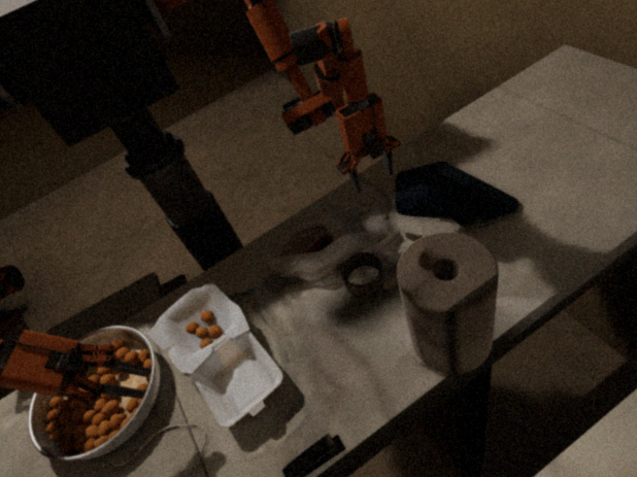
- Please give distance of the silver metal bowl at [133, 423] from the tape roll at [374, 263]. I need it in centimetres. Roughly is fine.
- 56 cm
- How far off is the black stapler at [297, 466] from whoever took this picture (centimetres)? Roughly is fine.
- 73 cm
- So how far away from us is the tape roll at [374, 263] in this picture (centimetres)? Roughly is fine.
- 96 cm
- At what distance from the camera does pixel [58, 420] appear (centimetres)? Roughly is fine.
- 90 cm
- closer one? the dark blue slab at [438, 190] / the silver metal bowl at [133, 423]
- the silver metal bowl
